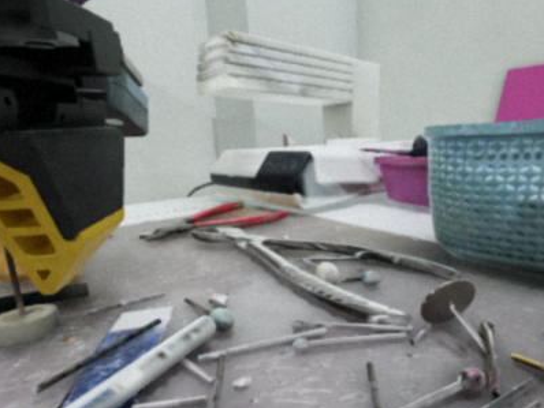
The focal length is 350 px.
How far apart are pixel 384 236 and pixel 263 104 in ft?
1.337

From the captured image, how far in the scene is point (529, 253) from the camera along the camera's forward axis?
15.9 centimetres

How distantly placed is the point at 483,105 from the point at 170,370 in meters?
0.567

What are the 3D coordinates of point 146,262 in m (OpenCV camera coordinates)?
(-0.079, 0.040, 0.244)

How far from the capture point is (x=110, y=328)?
6.18 inches

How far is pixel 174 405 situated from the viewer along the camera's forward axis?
0.332ft

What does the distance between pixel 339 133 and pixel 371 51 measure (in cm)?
27.3

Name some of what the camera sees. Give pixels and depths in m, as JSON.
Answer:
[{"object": "white bench machine", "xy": [272, 179], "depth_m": 0.379}, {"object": "thin dark rod", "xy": [222, 359], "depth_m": 0.119}, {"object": "off-white polishing wheel", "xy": [18, 326], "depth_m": 0.149}]

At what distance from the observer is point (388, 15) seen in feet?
2.041

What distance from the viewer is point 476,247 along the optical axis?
18.2 cm

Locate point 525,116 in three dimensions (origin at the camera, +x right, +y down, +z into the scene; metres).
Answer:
(0.344, -0.118, 0.429)

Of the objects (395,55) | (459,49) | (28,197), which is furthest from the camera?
(395,55)

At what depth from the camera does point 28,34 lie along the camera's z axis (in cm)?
10.7

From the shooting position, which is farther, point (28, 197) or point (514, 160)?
point (514, 160)

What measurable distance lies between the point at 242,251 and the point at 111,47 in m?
0.150

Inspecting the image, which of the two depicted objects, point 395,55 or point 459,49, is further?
point 395,55

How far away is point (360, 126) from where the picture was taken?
0.479m

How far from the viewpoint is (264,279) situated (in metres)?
0.197
